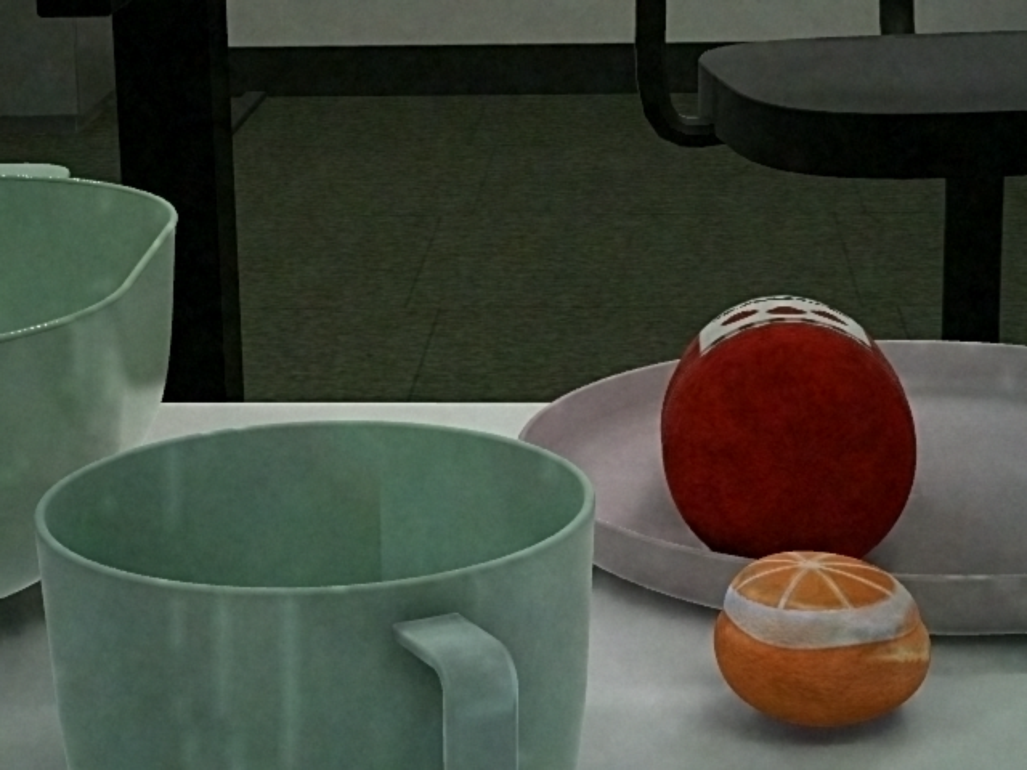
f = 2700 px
Q1. What would you say the width of the orange is? A rough figure will do. Tell me briefly.
A1. 0.06 meters

